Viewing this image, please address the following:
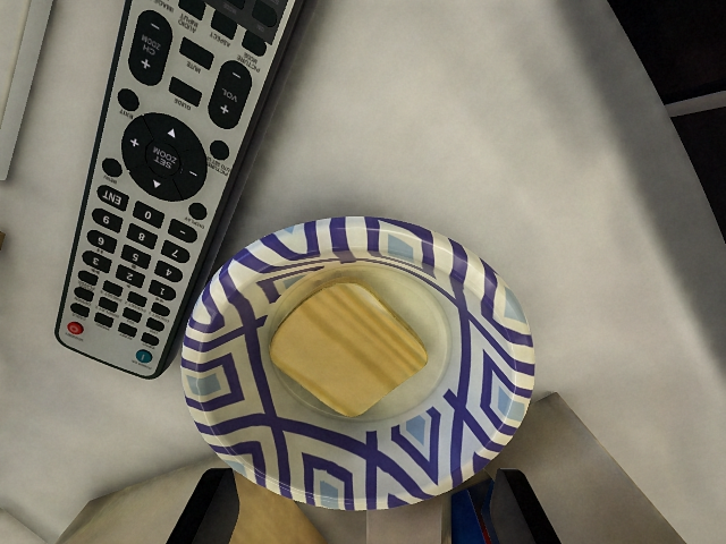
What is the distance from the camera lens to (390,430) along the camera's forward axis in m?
0.162

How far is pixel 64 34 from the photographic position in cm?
10.9

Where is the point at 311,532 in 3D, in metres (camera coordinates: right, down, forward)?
(-0.037, 0.186, 0.201)

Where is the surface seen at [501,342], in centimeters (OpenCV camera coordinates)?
(5.6, 2.9, 11.4)

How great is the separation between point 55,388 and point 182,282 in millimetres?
131

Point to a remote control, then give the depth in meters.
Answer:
(129, 232), 0.112 meters

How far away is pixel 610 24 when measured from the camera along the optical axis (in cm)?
10.7

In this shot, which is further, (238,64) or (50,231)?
(50,231)

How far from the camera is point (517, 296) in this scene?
0.145m

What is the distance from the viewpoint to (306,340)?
0.464 ft

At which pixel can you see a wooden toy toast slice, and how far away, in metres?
(321, 341), 0.142 metres

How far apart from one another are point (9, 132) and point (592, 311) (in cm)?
28.1

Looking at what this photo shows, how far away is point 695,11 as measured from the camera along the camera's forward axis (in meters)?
0.703

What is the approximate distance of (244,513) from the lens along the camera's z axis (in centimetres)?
15.7

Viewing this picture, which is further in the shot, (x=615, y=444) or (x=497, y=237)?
(x=615, y=444)

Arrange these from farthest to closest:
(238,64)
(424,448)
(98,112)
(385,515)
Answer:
(385,515)
(424,448)
(98,112)
(238,64)

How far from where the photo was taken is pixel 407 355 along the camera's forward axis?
144mm

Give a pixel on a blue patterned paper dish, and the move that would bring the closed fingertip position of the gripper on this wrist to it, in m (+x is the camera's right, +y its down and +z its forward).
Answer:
(477, 315), offset (0.048, -0.044, 0.021)

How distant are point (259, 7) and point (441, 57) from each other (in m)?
0.068

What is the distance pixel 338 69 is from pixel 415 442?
182 mm
